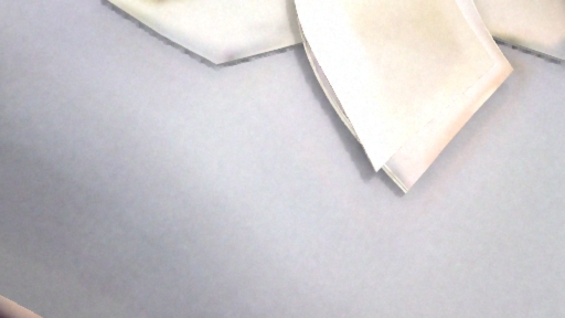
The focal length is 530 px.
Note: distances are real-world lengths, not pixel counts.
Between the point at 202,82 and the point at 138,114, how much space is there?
2.1cm

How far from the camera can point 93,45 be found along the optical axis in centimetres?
16.3

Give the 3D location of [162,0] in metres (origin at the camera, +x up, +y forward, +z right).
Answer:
(0.050, 0.168, -0.038)

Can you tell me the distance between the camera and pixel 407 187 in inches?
5.89

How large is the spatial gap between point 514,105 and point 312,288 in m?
0.09

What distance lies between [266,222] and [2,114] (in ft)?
0.27

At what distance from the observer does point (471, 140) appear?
162 millimetres

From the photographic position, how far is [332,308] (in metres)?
0.14

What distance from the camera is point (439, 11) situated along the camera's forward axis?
17.0 centimetres

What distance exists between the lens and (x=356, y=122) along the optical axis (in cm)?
15.4

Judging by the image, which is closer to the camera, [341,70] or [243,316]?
[243,316]

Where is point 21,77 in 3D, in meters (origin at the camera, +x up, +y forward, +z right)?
(0.024, 0.157, -0.077)

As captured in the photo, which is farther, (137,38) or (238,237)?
(137,38)

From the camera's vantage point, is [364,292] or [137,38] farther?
[137,38]

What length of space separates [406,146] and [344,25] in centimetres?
4.2

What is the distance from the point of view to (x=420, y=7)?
0.557 feet

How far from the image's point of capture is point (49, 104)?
0.15 meters
